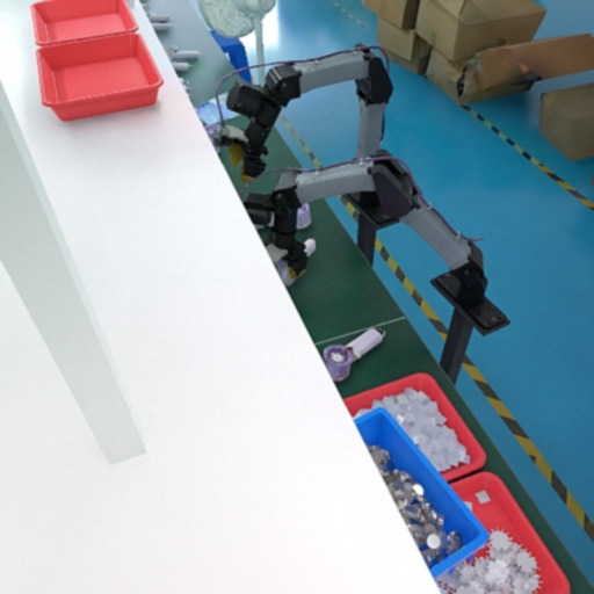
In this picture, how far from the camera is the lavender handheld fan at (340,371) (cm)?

124 cm.

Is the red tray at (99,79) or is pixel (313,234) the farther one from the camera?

Pixel (313,234).

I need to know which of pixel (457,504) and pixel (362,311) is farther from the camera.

Pixel (362,311).

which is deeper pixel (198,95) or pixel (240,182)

Pixel (198,95).

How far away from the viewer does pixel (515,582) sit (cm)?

93 cm.

